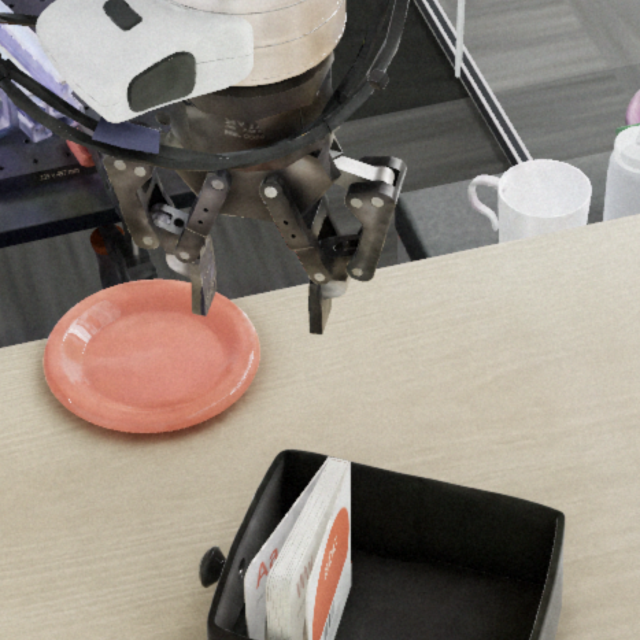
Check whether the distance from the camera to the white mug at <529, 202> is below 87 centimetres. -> No.
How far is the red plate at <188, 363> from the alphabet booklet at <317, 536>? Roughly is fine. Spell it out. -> Twenty-seven centimetres.
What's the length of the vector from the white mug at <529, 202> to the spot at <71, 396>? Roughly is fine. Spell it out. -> Fifty-five centimetres.
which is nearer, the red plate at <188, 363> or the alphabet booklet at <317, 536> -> The alphabet booklet.
